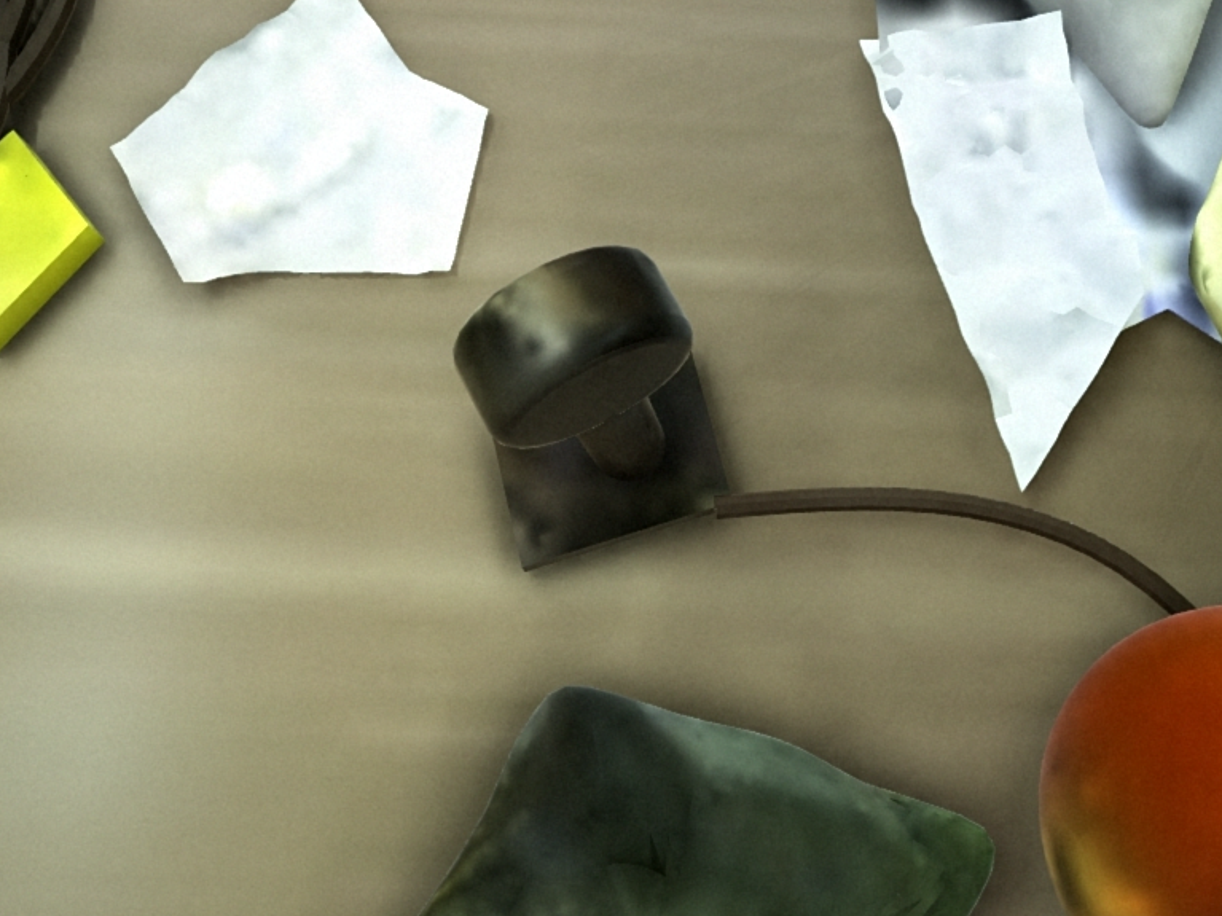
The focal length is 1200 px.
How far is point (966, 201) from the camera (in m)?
0.270
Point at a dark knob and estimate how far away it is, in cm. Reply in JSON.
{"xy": [631, 392], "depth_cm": 20.4}
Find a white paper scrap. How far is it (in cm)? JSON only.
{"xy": [289, 158], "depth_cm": 27.7}
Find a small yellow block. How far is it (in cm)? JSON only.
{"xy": [24, 220], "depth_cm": 26.1}
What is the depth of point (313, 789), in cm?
23.7
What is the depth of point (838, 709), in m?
0.246
